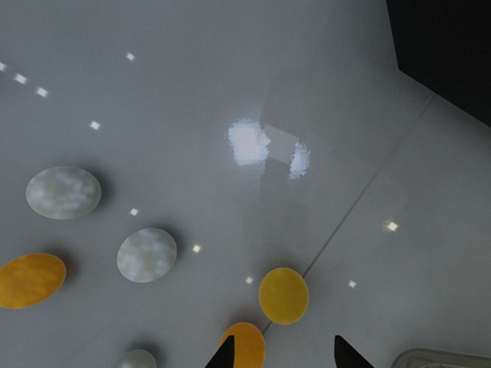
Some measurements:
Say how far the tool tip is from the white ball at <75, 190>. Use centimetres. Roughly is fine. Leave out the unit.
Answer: 17
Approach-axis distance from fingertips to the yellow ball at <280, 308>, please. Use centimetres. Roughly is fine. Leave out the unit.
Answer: 3
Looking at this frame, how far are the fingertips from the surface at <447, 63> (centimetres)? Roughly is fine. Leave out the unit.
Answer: 18
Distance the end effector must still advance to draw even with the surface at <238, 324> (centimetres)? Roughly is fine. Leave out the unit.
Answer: 6
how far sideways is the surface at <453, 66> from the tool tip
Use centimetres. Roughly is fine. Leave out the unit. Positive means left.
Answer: -9
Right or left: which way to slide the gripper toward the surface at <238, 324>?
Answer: left
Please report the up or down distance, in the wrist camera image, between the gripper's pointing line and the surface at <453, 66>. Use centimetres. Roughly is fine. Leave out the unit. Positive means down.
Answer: -16
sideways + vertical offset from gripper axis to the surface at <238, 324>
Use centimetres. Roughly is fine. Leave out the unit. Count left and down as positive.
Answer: (4, 4)
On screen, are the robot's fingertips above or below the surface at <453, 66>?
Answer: below
